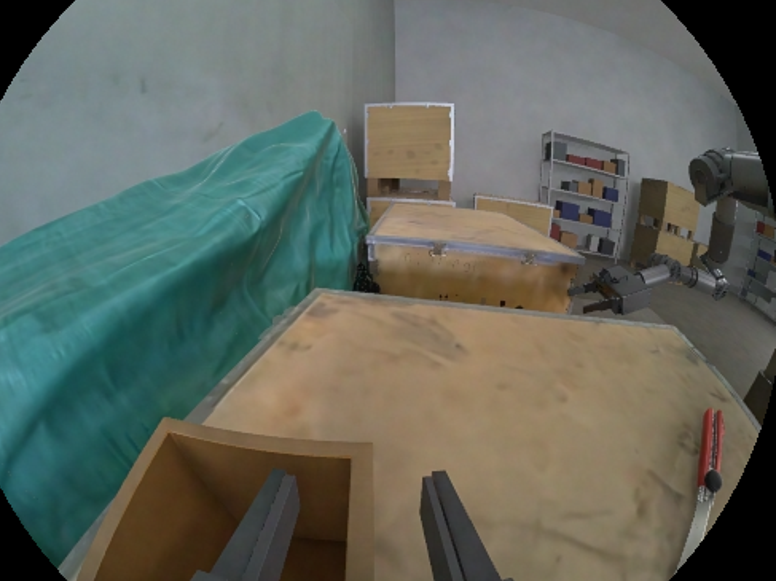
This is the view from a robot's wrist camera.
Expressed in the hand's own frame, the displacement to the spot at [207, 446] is five centimetres to the left, one centimetre up and one centimetre forward.
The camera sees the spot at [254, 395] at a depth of twenty-three centimetres.
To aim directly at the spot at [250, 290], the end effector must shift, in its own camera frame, up.
